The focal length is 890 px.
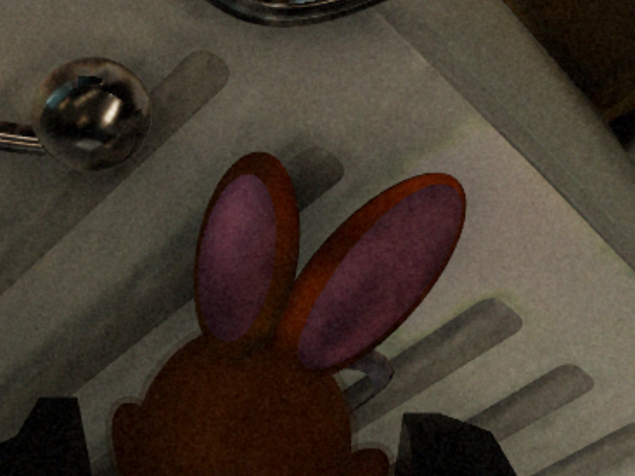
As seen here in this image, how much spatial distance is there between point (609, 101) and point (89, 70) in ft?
0.511

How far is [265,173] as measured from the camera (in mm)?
95

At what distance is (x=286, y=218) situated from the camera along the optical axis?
96 mm

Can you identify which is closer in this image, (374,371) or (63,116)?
(63,116)

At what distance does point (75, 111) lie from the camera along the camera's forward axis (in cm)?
9.0

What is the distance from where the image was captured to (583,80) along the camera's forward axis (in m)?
0.213

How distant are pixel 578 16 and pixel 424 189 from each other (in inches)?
4.97

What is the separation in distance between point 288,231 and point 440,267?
0.018m

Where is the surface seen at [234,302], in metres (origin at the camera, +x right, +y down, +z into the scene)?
(-0.009, 0.007, 0.098)

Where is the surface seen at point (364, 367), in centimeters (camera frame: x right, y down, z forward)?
(0.6, 1.6, 11.4)

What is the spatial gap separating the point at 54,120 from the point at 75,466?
0.040m

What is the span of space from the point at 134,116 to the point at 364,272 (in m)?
0.030

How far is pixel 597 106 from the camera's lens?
21.6 cm

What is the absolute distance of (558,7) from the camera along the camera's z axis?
0.203 meters

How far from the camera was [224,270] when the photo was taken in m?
0.097

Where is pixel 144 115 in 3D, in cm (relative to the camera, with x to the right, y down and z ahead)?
(-1.8, -1.3, 9.4)

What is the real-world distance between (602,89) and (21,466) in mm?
165

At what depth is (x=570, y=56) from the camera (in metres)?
0.210

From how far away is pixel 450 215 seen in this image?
0.320 ft
